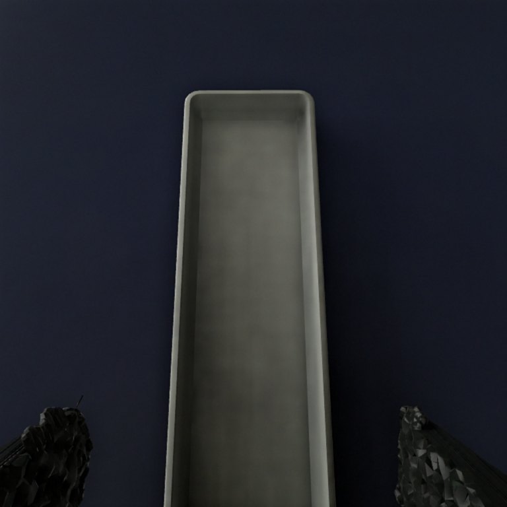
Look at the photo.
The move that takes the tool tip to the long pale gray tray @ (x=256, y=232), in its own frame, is 0.3cm right, 1.9cm up and 6.8cm forward.
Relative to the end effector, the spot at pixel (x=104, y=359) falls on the left.
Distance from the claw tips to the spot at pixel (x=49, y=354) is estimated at 7.5cm.
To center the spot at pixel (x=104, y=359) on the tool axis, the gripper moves 4.4cm left and 1.3cm down.
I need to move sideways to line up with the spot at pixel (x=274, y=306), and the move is 0.9cm right.
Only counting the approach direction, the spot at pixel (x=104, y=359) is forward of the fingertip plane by 4.2cm.
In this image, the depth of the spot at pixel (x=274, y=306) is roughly 14.3cm.
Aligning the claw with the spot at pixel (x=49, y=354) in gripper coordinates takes 6.1cm left and 1.2cm down.
